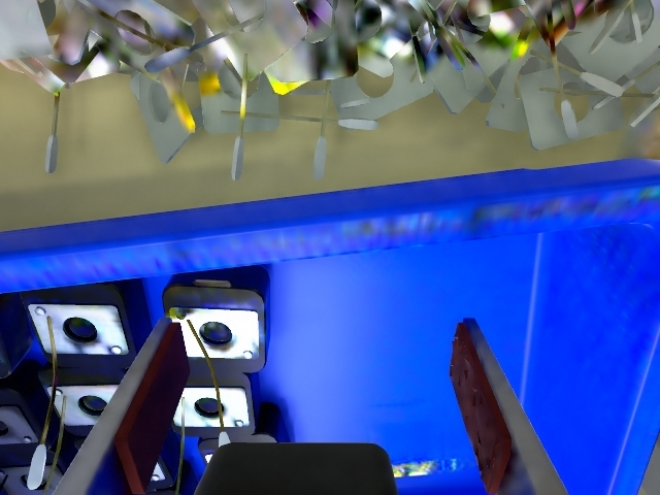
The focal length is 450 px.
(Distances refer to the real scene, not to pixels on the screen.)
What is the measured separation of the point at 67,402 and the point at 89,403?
10 millimetres

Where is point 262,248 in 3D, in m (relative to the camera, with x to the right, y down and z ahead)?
(-0.022, 0.000, 0.148)

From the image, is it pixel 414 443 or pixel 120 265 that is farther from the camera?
pixel 414 443

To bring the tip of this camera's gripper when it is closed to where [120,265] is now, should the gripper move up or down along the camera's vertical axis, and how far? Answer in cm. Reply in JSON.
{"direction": "up", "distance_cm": 2.6}

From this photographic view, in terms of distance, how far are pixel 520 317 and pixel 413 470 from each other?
13.8 centimetres

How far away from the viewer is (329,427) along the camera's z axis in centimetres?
28.0

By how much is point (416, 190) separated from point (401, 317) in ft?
0.337

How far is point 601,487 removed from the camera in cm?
22.0

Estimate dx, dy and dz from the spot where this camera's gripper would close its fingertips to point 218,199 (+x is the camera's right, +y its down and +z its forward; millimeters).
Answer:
(-47, -54, 62)

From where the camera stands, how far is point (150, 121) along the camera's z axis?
178 mm

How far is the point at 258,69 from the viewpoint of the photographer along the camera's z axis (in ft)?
0.508

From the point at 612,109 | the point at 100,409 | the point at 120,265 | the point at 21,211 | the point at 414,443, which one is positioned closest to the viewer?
the point at 120,265

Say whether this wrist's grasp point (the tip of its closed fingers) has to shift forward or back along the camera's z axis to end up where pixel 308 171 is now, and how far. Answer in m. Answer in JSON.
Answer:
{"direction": "forward", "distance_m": 0.055}

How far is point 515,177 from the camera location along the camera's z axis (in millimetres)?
149

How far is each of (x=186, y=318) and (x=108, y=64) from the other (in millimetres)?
107

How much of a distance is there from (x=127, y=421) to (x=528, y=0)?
16.7 cm

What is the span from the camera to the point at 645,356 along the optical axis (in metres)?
0.175

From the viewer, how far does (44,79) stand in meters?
0.160

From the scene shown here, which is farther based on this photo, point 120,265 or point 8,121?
point 8,121

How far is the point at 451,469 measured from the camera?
0.302 m

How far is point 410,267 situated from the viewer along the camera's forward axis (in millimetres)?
221

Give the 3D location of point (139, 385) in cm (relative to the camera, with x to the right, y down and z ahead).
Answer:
(-4.9, 3.5, 11.7)

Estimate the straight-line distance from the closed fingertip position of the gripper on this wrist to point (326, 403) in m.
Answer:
0.139

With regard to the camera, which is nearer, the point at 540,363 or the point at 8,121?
the point at 8,121

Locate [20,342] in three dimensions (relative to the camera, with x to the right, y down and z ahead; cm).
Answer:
(-15.5, 4.8, 22.7)

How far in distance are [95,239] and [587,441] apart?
238mm

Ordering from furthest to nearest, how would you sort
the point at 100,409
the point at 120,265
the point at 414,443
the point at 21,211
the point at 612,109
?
1. the point at 414,443
2. the point at 100,409
3. the point at 21,211
4. the point at 612,109
5. the point at 120,265
